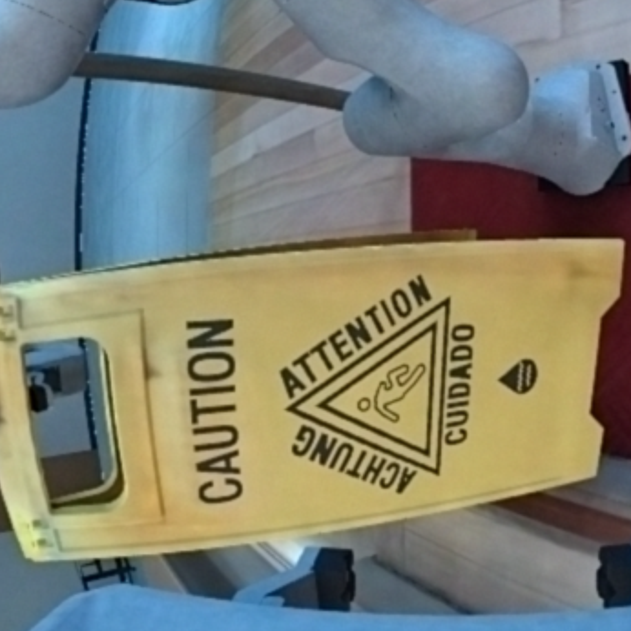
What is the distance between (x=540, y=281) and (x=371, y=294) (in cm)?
18.7

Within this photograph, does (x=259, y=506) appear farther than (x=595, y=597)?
No

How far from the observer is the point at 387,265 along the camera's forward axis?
43.3 centimetres

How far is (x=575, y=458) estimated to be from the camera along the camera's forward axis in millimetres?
553

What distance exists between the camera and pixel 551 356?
516 millimetres

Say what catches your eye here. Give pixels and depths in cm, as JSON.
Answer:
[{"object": "yellow caution sign", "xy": [347, 396], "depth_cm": 43.8}]

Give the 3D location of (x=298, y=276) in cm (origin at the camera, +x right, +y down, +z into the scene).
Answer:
(-1.3, -3.0, 40.8)

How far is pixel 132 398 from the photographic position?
37.4 cm

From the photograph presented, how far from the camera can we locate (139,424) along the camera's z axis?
0.379m

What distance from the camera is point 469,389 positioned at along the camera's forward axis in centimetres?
48.2

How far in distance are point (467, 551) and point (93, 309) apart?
76.2 centimetres

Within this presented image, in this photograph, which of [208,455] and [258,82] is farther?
[258,82]

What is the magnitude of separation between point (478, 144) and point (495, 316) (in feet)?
0.848

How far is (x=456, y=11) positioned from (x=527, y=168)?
1.814 feet

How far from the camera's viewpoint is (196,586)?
4.903ft

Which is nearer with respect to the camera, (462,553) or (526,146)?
(526,146)

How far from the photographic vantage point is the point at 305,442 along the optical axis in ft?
1.413

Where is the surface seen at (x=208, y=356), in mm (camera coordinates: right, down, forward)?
(-79, 29, 393)
